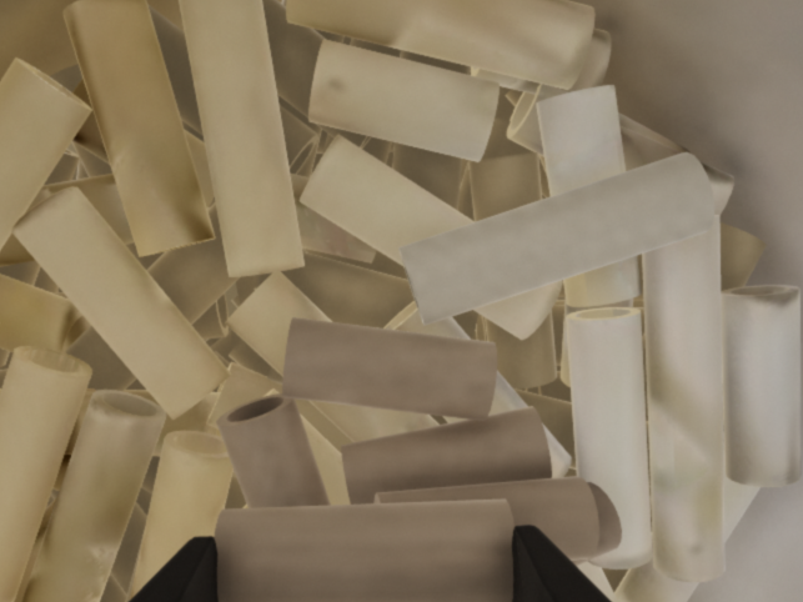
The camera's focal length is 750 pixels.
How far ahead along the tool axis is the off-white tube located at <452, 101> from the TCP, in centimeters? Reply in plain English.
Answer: Roughly 8.5 centimeters.
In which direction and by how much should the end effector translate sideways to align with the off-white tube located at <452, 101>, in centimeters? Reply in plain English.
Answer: Just about 2.0 centimeters to the right.
